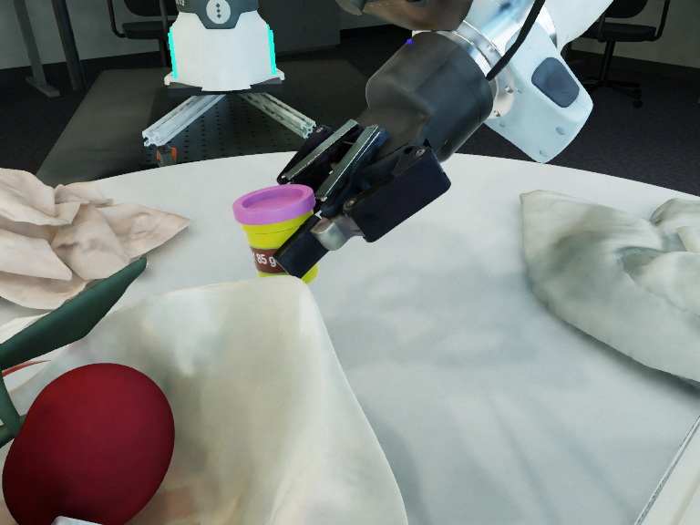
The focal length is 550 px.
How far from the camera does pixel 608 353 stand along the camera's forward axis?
373 millimetres

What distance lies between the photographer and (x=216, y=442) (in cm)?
28.0

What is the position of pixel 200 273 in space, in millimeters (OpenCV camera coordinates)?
(-124, 9, 460)

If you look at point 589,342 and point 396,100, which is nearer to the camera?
point 396,100

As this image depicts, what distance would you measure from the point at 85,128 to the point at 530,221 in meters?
0.77

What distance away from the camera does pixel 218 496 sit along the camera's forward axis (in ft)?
0.87

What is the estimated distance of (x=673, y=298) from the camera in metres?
0.35

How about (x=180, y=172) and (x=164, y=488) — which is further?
(x=180, y=172)

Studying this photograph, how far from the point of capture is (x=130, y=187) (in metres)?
0.62

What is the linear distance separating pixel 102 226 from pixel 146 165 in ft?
1.03

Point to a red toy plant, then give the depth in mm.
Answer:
(84,428), 222 mm

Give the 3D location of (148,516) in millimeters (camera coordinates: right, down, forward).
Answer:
(-95, 120, 259)

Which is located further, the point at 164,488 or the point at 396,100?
the point at 396,100

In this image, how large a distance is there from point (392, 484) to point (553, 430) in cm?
13.8

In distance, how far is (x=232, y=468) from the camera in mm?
268

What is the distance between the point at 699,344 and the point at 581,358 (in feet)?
0.22

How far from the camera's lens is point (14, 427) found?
0.786ft

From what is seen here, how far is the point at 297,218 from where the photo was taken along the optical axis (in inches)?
12.69
